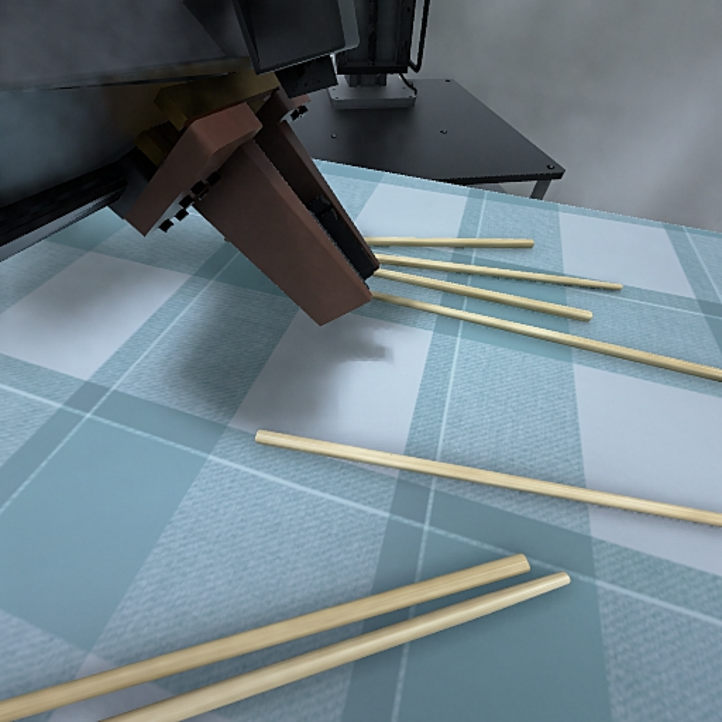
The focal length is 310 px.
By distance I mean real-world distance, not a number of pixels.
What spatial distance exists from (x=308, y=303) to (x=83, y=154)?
0.235 feet

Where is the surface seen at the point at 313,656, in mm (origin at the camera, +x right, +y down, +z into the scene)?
(-13, 81, 86)

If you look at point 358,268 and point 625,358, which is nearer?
point 358,268

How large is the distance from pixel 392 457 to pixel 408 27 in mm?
784

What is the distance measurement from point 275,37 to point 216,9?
2.3cm

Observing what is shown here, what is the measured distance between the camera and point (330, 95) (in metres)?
0.614

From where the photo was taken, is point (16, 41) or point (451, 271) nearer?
point (16, 41)

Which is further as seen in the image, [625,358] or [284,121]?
[625,358]

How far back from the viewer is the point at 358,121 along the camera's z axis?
0.571 meters

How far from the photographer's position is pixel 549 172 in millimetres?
459

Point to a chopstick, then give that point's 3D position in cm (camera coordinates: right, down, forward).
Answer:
(608, 349), at (12.3, -0.6, 15.4)

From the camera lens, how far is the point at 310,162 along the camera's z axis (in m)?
0.112

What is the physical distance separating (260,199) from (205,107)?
2.5 centimetres

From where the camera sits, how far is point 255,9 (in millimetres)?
70

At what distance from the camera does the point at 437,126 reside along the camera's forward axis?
566mm

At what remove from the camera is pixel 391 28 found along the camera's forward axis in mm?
587

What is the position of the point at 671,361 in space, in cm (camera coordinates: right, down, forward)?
(15.0, 0.0, 15.0)

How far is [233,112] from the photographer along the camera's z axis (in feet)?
0.249
